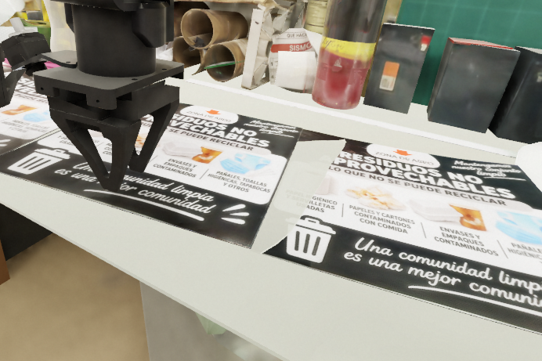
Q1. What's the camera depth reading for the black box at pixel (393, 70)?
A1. The black box at pixel (393, 70) sits about 65.3 cm away.

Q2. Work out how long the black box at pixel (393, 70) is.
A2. About 16.4 cm.

